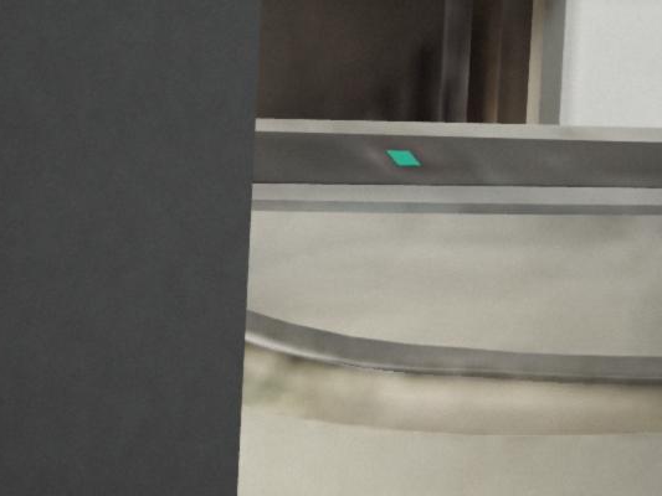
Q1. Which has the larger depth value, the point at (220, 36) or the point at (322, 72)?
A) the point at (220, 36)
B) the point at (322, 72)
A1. B) the point at (322, 72)

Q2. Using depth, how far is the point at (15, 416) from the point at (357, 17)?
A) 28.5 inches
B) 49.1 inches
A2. B) 49.1 inches

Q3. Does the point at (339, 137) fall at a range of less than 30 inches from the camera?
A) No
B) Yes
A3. A) No

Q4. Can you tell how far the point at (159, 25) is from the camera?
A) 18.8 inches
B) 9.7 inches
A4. A) 18.8 inches

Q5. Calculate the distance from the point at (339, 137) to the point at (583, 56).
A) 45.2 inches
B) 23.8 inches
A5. B) 23.8 inches

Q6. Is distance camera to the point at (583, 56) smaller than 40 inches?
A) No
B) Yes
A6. A) No

